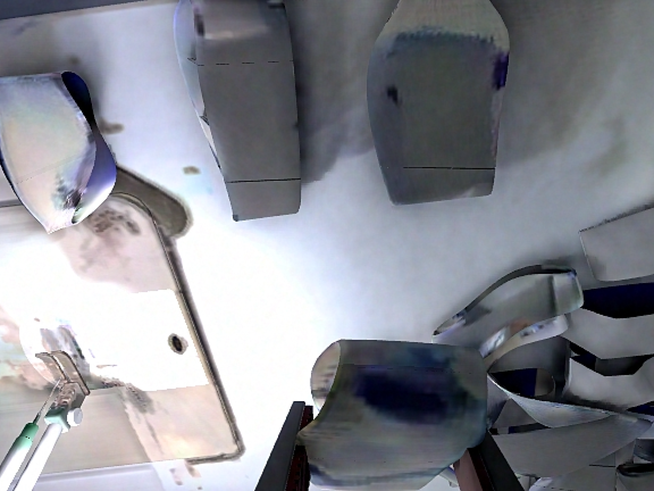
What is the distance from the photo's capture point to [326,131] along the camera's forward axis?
236 millimetres

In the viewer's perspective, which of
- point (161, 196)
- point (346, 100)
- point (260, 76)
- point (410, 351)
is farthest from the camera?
point (161, 196)

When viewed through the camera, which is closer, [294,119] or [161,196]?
[294,119]

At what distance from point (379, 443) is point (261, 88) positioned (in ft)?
0.439

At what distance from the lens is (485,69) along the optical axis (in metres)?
0.203

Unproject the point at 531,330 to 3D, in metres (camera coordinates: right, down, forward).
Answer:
(0.108, 0.044, 0.278)

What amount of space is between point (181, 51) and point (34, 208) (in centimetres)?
9.5

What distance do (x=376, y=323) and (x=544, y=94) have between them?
5.62 inches

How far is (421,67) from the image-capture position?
20.6 centimetres

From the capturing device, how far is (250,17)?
0.644 ft

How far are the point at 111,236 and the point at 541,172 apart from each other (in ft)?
0.670

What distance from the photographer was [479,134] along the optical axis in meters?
0.215

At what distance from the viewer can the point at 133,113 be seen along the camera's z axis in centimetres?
23.3

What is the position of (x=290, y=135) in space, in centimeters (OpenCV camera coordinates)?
(-1.4, -4.4, 21.7)

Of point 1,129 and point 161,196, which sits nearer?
point 1,129

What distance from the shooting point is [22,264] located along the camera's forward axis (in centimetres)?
27.4

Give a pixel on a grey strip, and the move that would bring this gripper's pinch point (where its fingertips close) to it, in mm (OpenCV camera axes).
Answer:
(640, 240), offset (130, -72, 49)

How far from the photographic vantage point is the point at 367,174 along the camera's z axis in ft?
0.809
